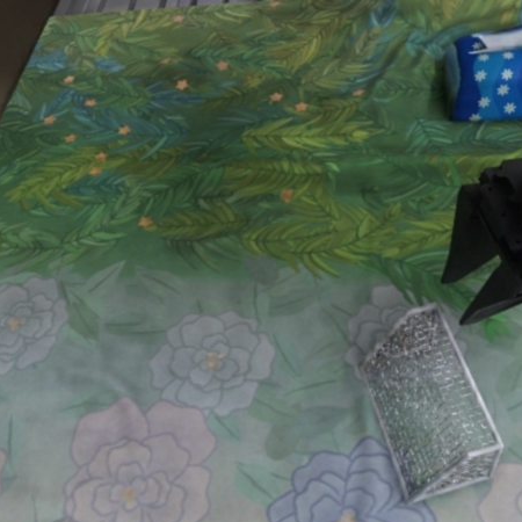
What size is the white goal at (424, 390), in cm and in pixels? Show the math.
True size ≈ 12.4 cm
Edge pixels: (399, 318), (459, 488)
Apparent size = sqrt((459 - 399)^2 + (488 - 318)^2) = 180 px
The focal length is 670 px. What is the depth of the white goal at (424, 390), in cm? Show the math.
Depth = focal length * true size / apparent size = 670 * 12.4 / 180 = 46.2 cm
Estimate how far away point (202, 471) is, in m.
0.487
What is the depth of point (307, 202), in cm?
61.8
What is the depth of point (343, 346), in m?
0.532
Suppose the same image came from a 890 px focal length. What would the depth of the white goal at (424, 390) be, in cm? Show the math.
Depth = focal length * true size / apparent size = 890 * 12.4 / 180 = 61.3 cm
